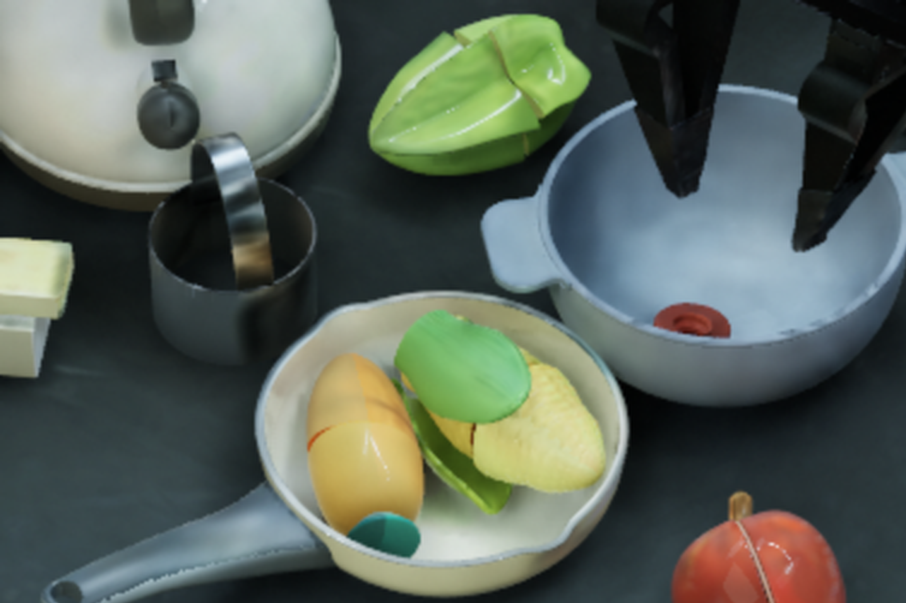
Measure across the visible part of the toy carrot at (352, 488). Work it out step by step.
True size: about 3.5 cm
Edge pixels: (312, 488), (422, 488)
Apparent size = 422 - 312 = 110 px
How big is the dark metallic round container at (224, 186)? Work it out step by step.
True size: about 7.9 cm
Edge pixels: (231, 132), (231, 364)
Apparent size = 364 - 132 = 232 px
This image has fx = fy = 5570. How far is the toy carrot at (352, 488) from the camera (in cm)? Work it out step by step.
Depth = focal length * true size / apparent size = 5570 * 3.5 / 110 = 177.2 cm
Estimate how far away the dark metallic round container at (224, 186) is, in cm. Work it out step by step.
Depth = focal length * true size / apparent size = 5570 * 7.9 / 232 = 189.7 cm
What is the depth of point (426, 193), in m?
1.877
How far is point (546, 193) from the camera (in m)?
1.802
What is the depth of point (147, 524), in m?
1.771
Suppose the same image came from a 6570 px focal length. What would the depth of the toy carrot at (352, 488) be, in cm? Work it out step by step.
Depth = focal length * true size / apparent size = 6570 * 3.5 / 110 = 209.0 cm
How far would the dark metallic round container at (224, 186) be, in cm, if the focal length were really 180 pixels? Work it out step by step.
Depth = focal length * true size / apparent size = 180 * 7.9 / 232 = 6.1 cm
